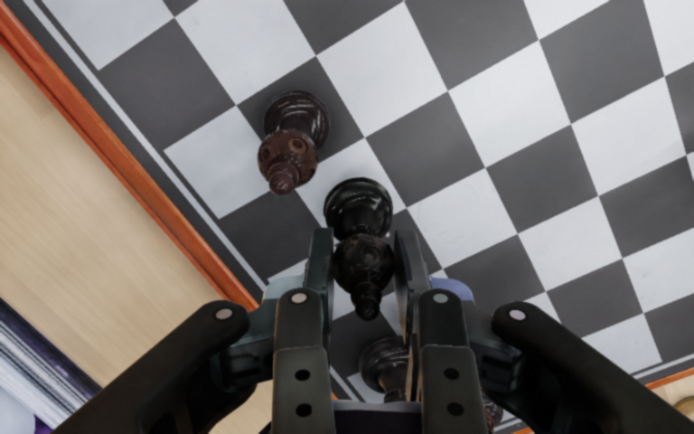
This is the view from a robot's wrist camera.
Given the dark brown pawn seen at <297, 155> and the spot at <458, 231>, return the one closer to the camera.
dark brown pawn seen at <297, 155>

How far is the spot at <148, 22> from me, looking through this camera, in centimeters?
19.2

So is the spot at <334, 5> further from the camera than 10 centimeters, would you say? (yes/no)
yes

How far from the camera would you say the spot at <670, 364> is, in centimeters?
27.8

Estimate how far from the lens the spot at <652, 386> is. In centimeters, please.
28.8

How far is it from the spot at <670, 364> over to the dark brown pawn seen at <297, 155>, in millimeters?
250

